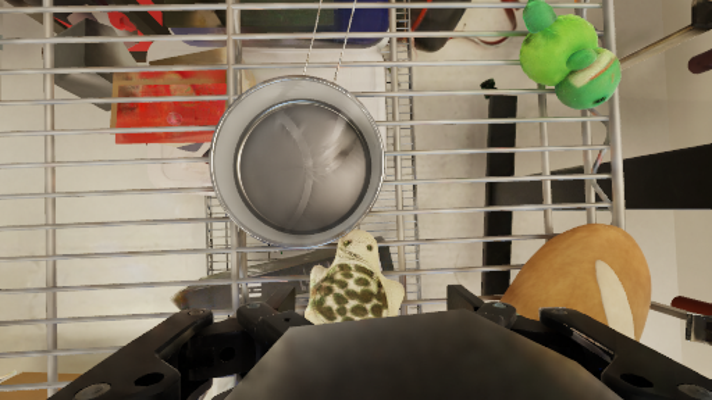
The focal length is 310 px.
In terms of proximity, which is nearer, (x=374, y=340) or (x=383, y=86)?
(x=374, y=340)

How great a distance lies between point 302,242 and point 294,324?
3.60 inches

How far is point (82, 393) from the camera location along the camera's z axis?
6.3 cm

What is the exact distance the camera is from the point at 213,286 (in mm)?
658

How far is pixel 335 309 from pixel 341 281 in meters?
0.016

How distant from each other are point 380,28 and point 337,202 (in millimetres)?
517

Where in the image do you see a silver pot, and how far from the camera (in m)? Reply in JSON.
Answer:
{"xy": [276, 177], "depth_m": 0.203}

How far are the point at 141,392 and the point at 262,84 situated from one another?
153 mm

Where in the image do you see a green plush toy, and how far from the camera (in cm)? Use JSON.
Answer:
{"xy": [562, 47], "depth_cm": 18.6}

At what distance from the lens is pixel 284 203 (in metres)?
0.203

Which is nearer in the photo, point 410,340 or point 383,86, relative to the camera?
point 410,340

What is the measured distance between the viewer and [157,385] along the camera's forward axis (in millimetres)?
67

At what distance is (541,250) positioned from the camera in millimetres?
193

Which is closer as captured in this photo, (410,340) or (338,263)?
(410,340)

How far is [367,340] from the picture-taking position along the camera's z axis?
3.6 cm

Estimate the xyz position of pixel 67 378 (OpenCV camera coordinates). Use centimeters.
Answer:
(-77.4, 48.0, 84.4)

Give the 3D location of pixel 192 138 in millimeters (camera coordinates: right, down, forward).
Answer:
(-220, -83, 424)

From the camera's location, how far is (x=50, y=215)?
7.96 inches

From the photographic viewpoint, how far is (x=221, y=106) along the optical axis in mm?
426
